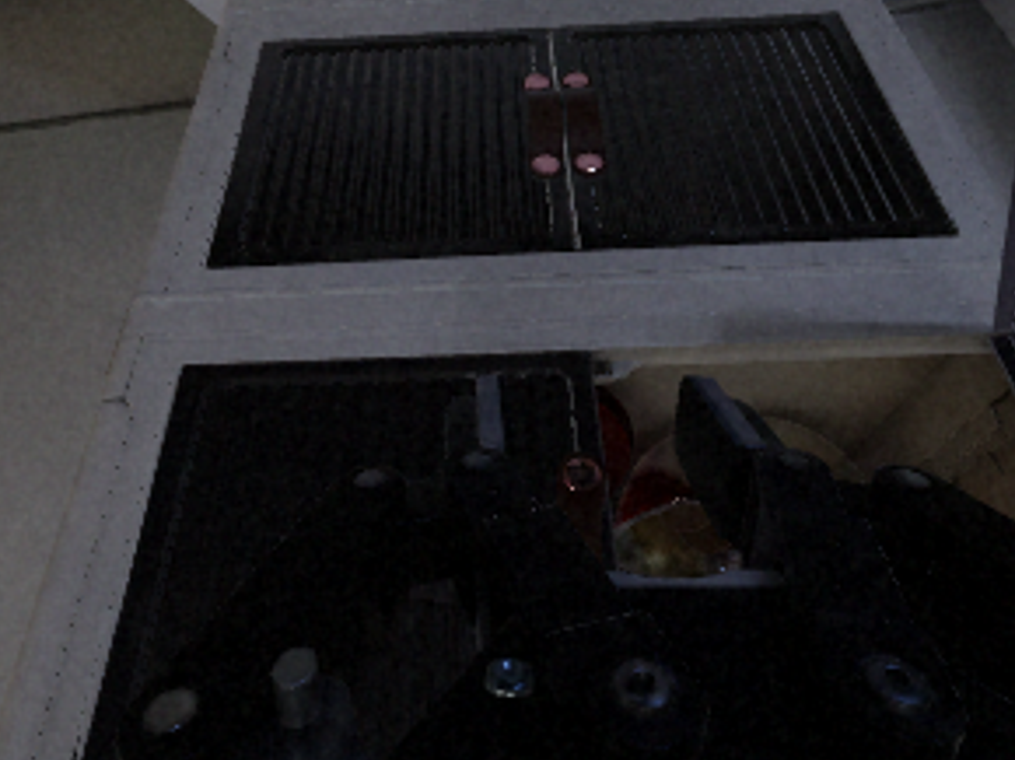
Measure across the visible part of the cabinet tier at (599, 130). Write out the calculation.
Actual size ~ 45.9 cm
Opposite edges: (179, 151), (951, 113)
Size in the image = sqrt((951 - 179)**2 + (151 - 113)**2) = 773 px
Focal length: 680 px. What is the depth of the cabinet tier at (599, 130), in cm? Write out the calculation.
Depth = focal length * actual size / size in the image = 680 * 45.9 / 773 = 40.4 cm
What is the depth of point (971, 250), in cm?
34.3
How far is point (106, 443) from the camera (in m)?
0.301
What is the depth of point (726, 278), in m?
0.339
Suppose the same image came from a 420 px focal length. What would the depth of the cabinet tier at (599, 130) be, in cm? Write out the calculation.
Depth = focal length * actual size / size in the image = 420 * 45.9 / 773 = 24.9 cm
